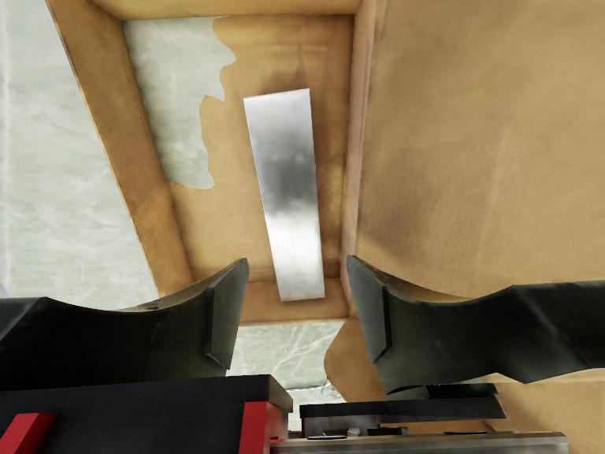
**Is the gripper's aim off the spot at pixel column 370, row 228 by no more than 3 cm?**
No

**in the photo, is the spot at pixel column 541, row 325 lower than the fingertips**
Yes

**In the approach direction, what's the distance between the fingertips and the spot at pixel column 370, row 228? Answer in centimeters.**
2.3

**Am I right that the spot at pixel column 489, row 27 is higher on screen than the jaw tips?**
Yes

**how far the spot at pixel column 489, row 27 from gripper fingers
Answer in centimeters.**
14.0

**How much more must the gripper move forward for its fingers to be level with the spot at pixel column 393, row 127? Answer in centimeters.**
4.4

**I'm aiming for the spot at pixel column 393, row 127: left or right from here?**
right

